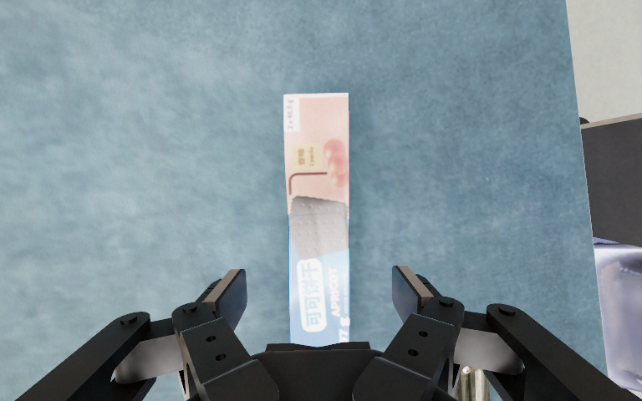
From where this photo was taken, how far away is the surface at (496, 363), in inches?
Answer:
3.6 in
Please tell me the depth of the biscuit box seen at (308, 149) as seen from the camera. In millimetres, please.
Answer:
205 mm
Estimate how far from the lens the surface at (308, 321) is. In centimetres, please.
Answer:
21.8 cm
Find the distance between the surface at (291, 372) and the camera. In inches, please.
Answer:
2.7 in
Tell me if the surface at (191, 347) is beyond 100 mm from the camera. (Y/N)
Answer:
N
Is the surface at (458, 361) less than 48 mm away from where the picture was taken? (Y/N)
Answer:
N
